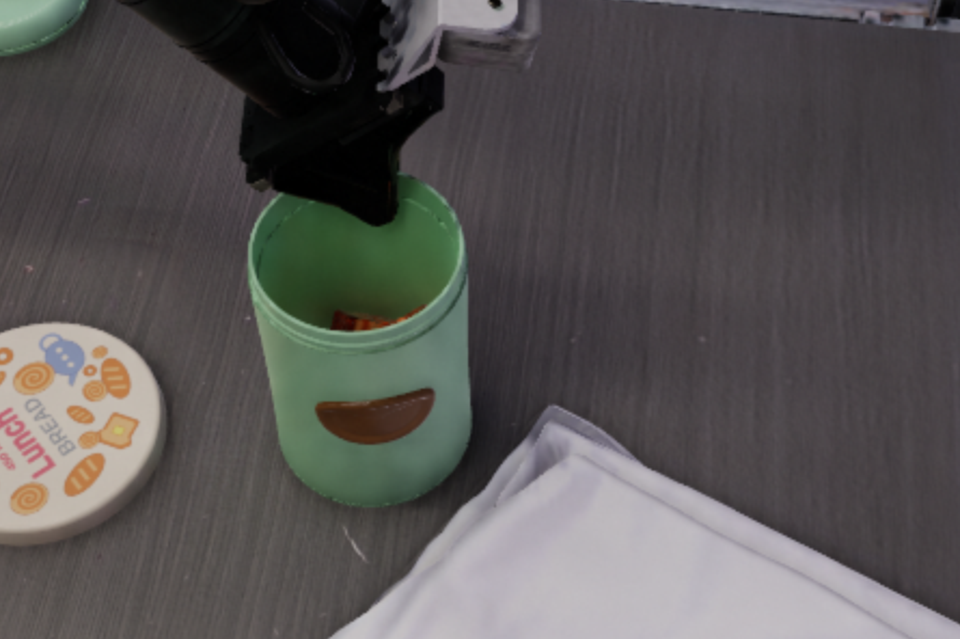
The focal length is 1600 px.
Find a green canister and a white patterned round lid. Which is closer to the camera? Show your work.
Green canister: pixel (378, 396), depth ≈ 77.0 cm
White patterned round lid: pixel (35, 467), depth ≈ 85.3 cm
Comparison: 77.0 < 85.3
Closer: green canister
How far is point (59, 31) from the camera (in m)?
1.06
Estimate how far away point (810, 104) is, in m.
1.03
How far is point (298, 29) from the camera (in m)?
0.68
